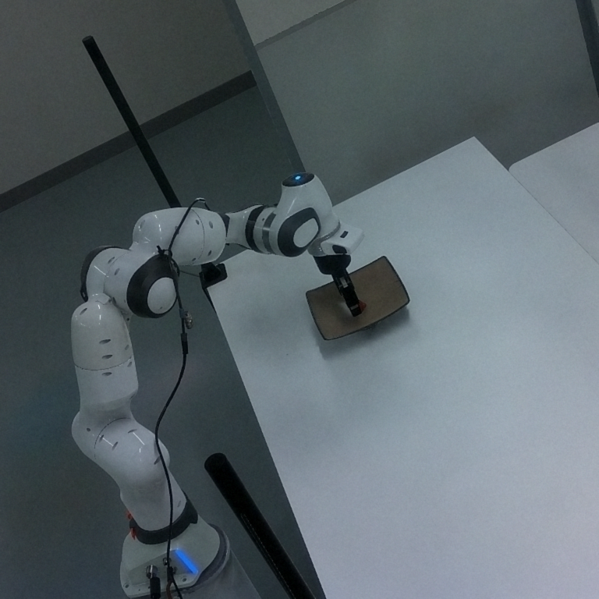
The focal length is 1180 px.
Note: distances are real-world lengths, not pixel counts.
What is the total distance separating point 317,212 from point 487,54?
129.4cm

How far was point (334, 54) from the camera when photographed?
334.9cm

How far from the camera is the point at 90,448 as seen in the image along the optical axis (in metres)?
2.252

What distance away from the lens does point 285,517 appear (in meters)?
3.368

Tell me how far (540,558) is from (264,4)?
5.988 ft

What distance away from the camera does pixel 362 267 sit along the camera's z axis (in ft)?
8.896

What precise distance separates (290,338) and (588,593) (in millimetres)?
1026

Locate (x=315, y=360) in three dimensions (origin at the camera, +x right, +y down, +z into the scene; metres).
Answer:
(0.036, 0.136, 2.612)

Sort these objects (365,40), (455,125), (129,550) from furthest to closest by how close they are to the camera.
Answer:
1. (455,125)
2. (365,40)
3. (129,550)

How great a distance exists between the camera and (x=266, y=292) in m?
2.888

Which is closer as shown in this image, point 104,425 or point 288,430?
point 104,425

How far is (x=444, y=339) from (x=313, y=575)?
0.970 m

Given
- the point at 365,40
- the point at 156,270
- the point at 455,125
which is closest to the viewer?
the point at 156,270

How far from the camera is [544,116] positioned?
3.652 m

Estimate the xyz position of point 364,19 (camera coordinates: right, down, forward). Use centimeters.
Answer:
(18.4, -79.2, 332.1)

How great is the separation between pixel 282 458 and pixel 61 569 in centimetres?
142.4

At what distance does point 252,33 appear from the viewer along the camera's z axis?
3.246 meters

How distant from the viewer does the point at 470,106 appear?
3.559m

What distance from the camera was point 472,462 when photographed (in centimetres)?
220.4

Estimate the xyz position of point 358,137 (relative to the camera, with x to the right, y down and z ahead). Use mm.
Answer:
(175, -482, 3502)

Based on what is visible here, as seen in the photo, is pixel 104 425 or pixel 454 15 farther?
pixel 454 15

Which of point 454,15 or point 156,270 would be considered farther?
point 454,15

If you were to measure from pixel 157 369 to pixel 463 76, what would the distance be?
150.3 centimetres
